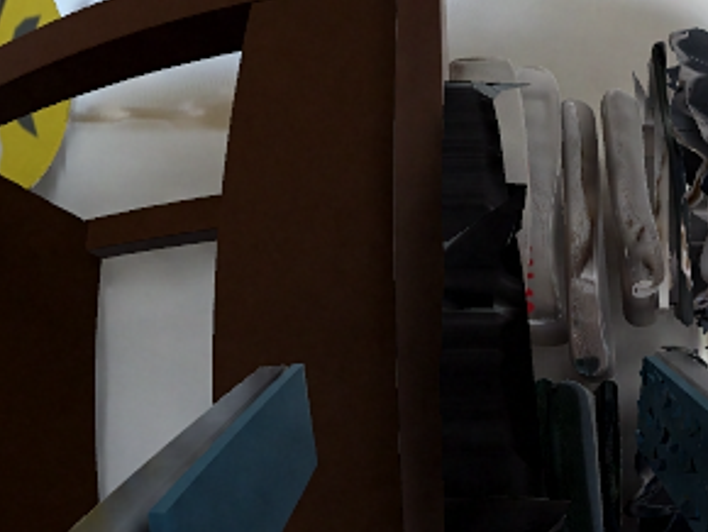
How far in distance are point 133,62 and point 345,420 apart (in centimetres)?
24.4

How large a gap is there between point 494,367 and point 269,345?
0.117 meters

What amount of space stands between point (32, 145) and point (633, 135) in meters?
0.710

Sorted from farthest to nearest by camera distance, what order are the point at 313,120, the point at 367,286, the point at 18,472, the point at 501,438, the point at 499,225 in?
1. the point at 18,472
2. the point at 313,120
3. the point at 367,286
4. the point at 499,225
5. the point at 501,438

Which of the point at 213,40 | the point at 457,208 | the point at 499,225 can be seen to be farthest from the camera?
the point at 213,40

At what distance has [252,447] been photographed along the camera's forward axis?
0.070m

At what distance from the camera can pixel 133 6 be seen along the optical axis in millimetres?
277

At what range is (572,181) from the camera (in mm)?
398

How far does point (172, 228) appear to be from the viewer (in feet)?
1.901

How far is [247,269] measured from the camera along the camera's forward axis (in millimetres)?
215

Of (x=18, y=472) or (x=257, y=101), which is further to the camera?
(x=18, y=472)

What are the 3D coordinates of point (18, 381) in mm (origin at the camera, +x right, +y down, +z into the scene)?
(-339, 91, 467)

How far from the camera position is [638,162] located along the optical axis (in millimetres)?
369

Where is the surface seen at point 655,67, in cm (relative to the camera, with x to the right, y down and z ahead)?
(22.8, -17.4, 37.5)

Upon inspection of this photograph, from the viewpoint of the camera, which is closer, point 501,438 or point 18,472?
point 501,438

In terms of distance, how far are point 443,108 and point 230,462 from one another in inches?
6.26

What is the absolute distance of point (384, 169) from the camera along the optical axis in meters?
0.215

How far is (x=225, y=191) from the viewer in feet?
0.745

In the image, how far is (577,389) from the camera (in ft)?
1.135

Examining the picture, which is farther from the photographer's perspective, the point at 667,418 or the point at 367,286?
the point at 367,286

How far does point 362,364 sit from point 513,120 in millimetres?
257

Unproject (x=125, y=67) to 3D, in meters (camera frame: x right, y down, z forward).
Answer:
(-0.139, -0.123, 0.298)

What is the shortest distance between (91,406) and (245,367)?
473 mm
